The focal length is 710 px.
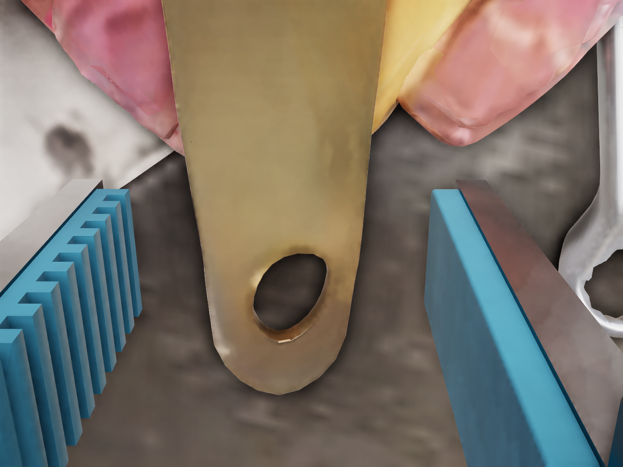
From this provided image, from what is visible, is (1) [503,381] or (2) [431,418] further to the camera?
(2) [431,418]

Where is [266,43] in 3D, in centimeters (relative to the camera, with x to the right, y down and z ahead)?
(-0.5, -2.0, 7.6)

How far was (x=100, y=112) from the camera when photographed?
10.1cm

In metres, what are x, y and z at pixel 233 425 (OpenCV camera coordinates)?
(-0.013, 0.032, 0.118)

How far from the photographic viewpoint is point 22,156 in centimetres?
10.3

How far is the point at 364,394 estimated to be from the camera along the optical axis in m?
0.115

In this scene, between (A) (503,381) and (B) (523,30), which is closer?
(A) (503,381)

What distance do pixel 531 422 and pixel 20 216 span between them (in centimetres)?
8.5

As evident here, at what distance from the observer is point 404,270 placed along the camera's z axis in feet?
0.355

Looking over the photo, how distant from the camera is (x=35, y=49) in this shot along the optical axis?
0.099 metres

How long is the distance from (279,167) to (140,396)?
54mm

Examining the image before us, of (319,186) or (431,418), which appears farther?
(431,418)

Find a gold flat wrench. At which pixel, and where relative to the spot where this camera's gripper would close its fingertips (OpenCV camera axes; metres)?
(233,70), offset (-0.004, -0.019, -0.011)

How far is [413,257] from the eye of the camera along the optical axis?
0.108 m

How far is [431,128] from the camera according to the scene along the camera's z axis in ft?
0.281

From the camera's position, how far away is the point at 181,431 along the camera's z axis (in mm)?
119
